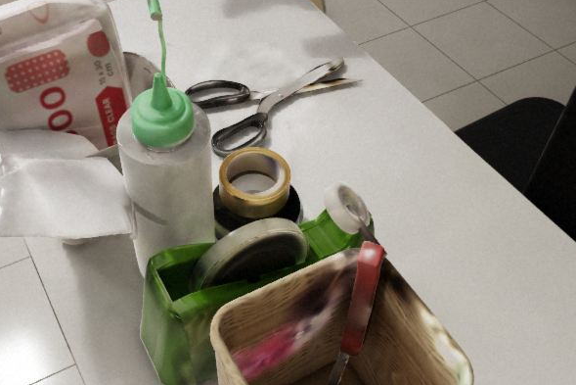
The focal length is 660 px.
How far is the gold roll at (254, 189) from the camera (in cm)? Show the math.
True size: about 7.0 cm
Endpoints: (254, 146), (254, 218)
Size in pixels = 218 - 146 = 72 px
Depth = focal length * true size / size in pixels = 660 * 7.0 / 72 = 64.2 cm
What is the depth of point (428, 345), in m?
0.415
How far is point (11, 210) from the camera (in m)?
0.484
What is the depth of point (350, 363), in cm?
55.1
